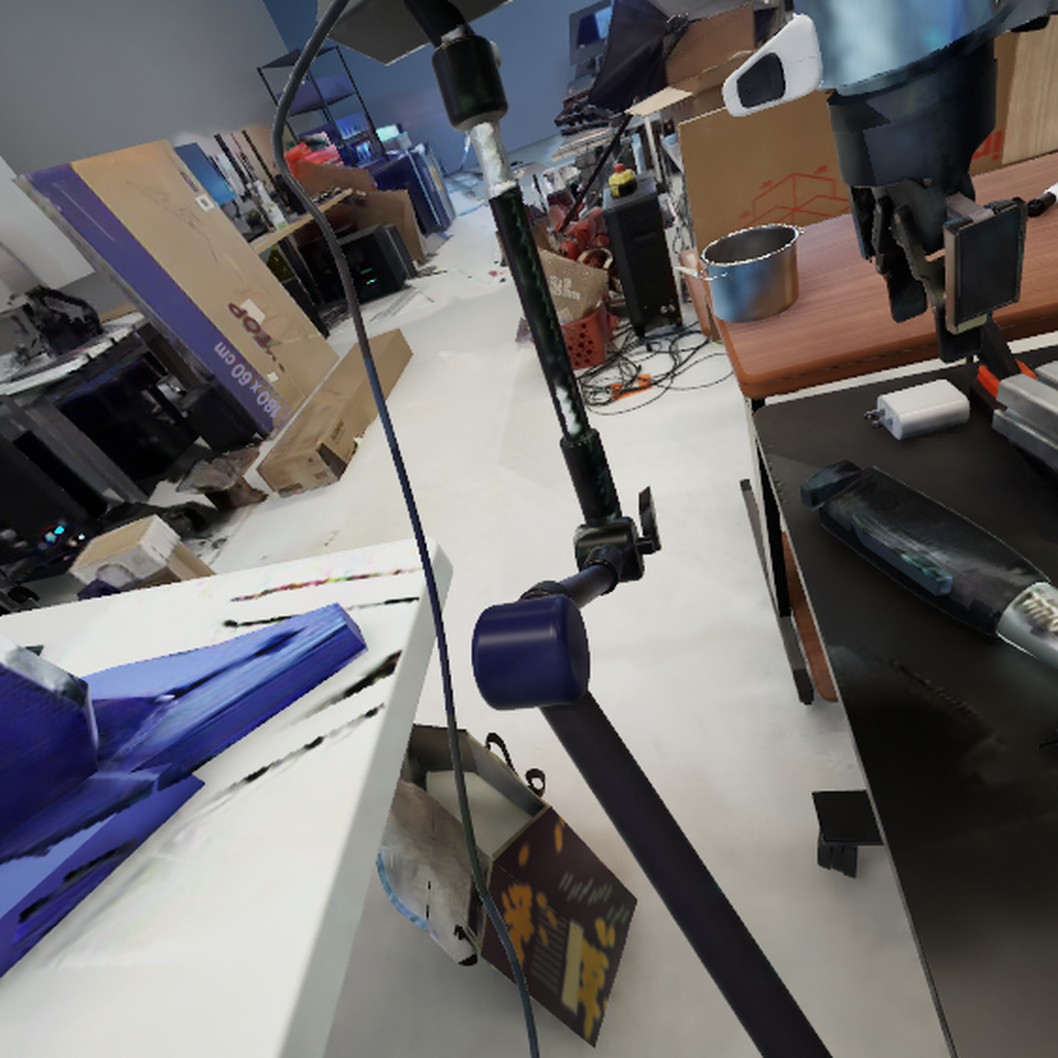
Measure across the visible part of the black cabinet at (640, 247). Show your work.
Real size ≈ 51.7 cm
Edges: (628, 197), (661, 328)
Size in the image = sqrt((661 - 628)^2 + (328 - 197)^2) = 135 px
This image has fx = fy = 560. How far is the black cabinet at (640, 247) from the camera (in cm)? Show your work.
Distance = focal length * real size / size in the image = 560 * 51.7 / 135 = 214.5 cm
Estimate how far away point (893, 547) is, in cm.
31.6
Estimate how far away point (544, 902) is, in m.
0.736
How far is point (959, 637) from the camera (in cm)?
30.0
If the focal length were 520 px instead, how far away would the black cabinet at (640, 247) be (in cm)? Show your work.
Distance = focal length * real size / size in the image = 520 * 51.7 / 135 = 199.1 cm
